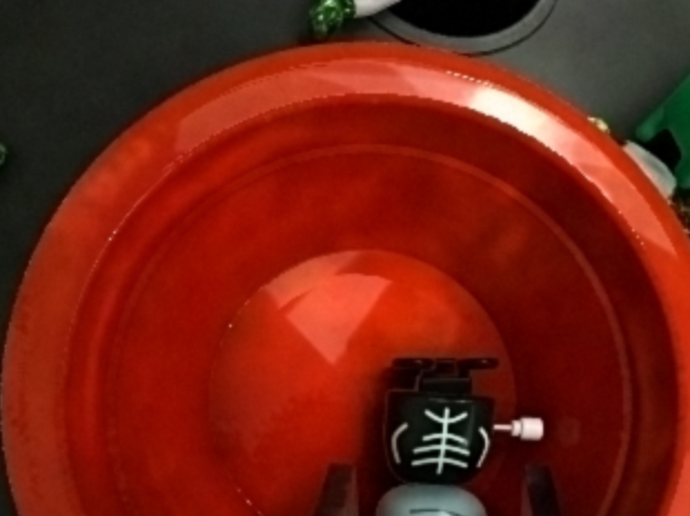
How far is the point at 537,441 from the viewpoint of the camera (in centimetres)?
19.0

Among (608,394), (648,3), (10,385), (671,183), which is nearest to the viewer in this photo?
(10,385)

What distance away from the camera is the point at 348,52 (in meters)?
0.160

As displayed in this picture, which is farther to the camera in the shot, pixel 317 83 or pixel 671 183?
pixel 671 183

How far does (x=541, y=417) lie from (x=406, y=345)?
4.5cm

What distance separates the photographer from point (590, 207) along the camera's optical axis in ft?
0.530

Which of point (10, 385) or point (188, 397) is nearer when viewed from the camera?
point (10, 385)

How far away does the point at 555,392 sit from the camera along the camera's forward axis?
7.42 inches

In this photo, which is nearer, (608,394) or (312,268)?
(608,394)

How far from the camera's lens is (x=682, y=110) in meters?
0.188

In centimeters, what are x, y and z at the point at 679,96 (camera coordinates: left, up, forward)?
(-10.3, 4.8, 18.9)

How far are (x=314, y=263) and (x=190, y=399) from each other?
54 mm

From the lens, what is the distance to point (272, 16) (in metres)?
0.215

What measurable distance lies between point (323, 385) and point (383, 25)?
0.116 m

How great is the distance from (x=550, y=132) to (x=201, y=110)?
0.084m

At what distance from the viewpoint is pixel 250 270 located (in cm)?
19.3

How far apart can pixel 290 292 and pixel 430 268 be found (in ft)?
0.139

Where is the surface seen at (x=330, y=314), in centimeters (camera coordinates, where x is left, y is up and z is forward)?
(0.4, -1.7, 20.0)

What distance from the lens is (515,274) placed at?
0.625ft

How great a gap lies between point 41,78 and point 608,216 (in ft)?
0.586

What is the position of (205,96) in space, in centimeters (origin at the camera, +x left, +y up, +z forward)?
(3.3, 3.7, 15.5)

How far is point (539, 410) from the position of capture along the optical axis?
192 mm

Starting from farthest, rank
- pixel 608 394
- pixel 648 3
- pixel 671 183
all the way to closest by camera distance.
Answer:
pixel 648 3, pixel 671 183, pixel 608 394
